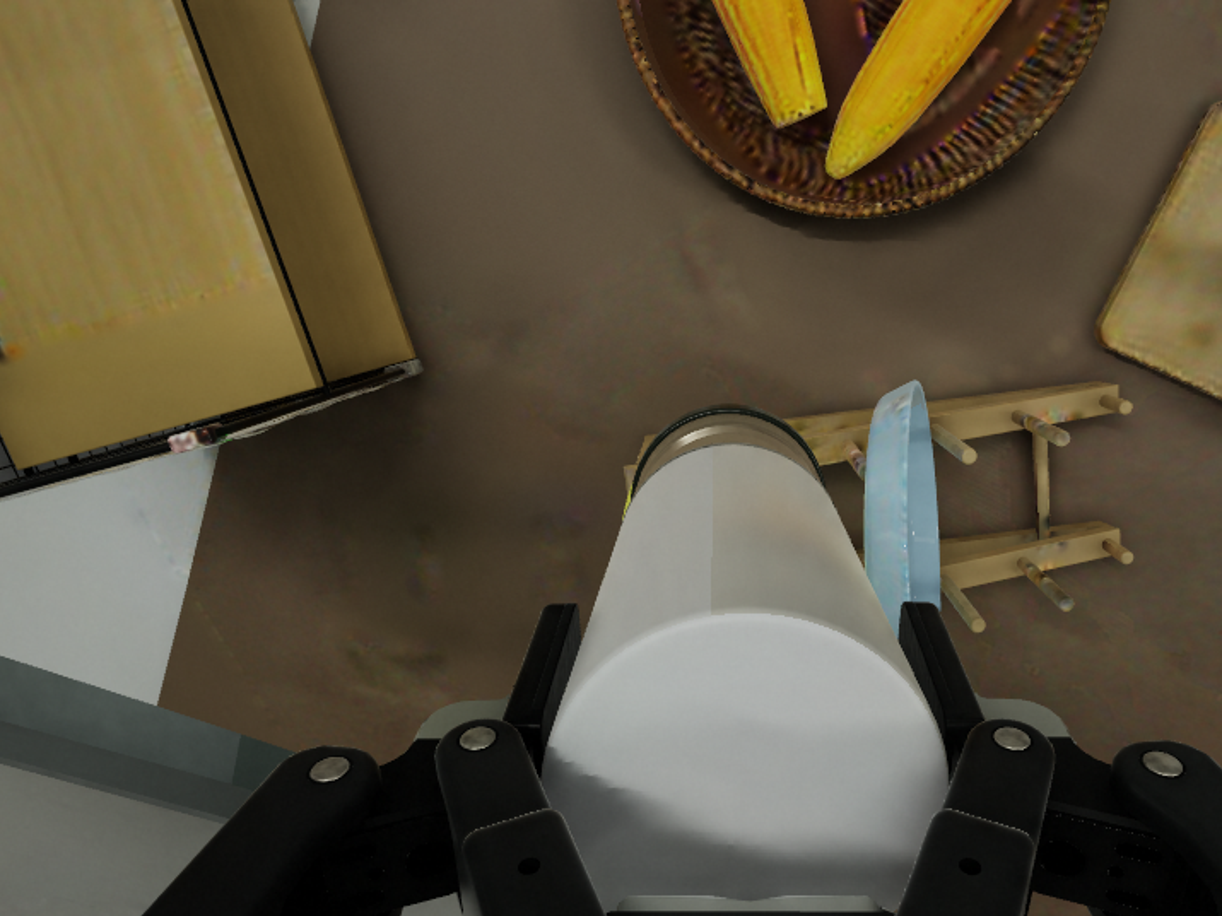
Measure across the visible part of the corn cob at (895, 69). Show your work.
Physical size ~ 4.4 cm
Endpoints: (871, 51), (934, 98)
Size in pixels = sqrt((934 - 871)**2 + (98 - 51)**2) = 79 px
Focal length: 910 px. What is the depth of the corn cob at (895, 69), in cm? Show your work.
Depth = focal length * physical size / size in pixels = 910 * 4.4 / 79 = 50.7 cm
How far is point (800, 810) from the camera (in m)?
0.135
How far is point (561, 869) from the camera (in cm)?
9.9
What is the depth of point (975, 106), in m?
0.548
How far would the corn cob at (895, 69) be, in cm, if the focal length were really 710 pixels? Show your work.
Depth = focal length * physical size / size in pixels = 710 * 4.4 / 79 = 39.5 cm
